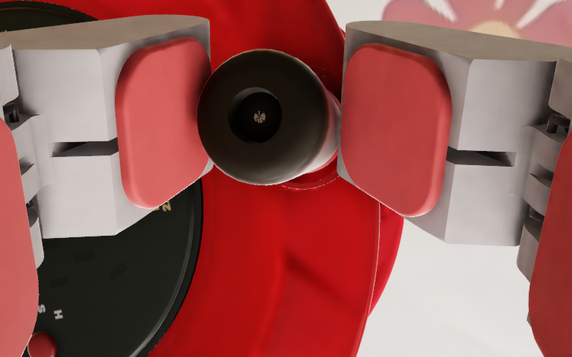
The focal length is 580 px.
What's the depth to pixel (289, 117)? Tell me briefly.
It's roughly 11.2 centimetres from the lens.

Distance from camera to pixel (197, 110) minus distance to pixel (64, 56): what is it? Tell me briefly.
By about 2.3 centimetres.

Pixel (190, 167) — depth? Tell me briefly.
12.3 centimetres or so.

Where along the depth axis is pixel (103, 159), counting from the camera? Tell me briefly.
About 10.2 centimetres.

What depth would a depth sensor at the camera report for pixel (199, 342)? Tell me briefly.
Looks like 17.4 centimetres.

